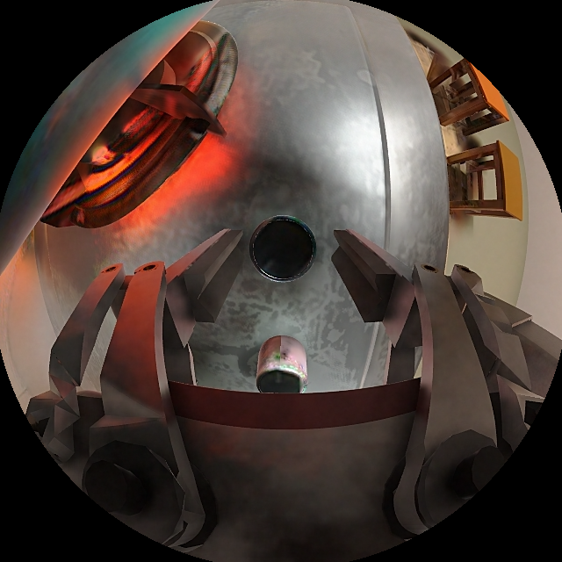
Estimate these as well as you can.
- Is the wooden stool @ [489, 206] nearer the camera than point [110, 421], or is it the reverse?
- Point [110, 421], it seems.
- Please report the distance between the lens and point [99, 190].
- Close to 11.3 cm.
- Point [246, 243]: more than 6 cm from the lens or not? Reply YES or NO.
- YES
